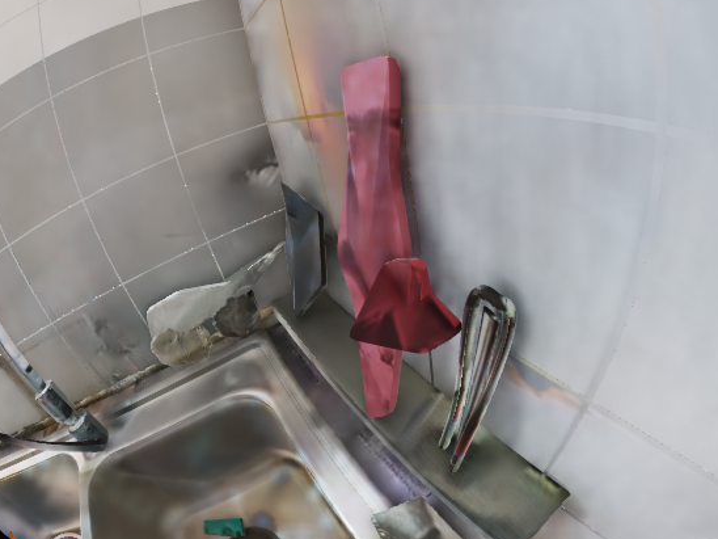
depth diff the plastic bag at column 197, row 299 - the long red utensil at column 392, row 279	21.5cm.
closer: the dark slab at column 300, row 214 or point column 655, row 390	Point column 655, row 390.
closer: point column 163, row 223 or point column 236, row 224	Point column 163, row 223.
